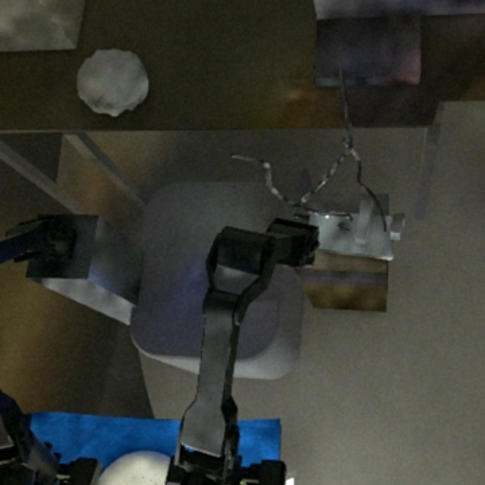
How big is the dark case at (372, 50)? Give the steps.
Physical size ≈ 22.4 cm
Endpoints: (315, 52), (421, 49)
Apparent size = √((421 - 315)² + (52 - 49)²) = 106 px
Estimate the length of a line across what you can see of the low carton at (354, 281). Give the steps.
Physical size ≈ 22.5 cm
Endpoints: (297, 278), (387, 284)
Apparent size = √((387 - 297)² + (284 - 278)²) = 90 px
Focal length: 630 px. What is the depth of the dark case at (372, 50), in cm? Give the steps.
Depth = focal length × physical size / apparent size = 630 × 22.4 / 106 = 133.1 cm
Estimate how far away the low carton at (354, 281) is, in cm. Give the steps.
Depth = focal length × physical size / apparent size = 630 × 22.5 / 90 = 157.5 cm
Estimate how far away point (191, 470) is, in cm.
86.1
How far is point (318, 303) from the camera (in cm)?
186.7
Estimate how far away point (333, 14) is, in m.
1.395
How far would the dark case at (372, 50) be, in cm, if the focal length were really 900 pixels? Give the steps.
Depth = focal length × physical size / apparent size = 900 × 22.4 / 106 = 190.2 cm
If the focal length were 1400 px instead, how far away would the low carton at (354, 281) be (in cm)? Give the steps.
Depth = focal length × physical size / apparent size = 1400 × 22.5 / 90 = 350.0 cm
